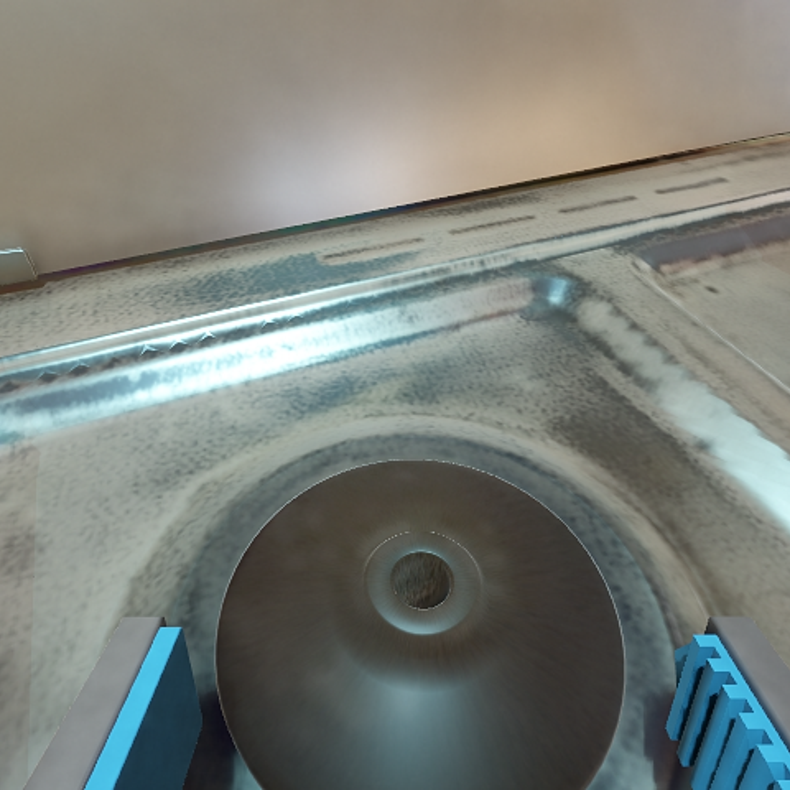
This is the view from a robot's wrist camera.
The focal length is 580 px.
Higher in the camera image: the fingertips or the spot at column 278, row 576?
The spot at column 278, row 576.
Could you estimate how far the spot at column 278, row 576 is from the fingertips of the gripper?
4.1 centimetres.
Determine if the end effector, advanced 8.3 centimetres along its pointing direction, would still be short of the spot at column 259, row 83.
Yes.
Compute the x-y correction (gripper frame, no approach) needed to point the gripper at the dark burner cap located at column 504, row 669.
Right 1.3 centimetres, down 1.1 centimetres.
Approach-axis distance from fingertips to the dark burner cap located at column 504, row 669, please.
1.0 centimetres.
